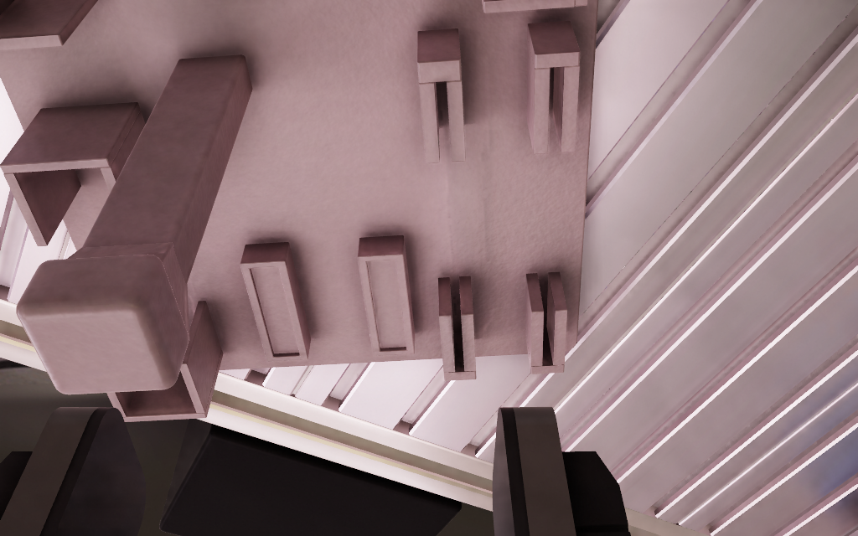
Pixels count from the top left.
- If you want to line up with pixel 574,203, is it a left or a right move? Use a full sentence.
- Pixel 574,203 lies to the gripper's right.
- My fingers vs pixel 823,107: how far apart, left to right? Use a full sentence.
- Taken left-right from the claw, pixel 823,107 is located 163 millimeters to the right.
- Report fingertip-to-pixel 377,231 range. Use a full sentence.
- The Euclidean distance from the gripper fingertips to pixel 377,231 is 232 millimeters.
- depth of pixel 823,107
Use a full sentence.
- The depth at pixel 823,107 is 307 millimeters.
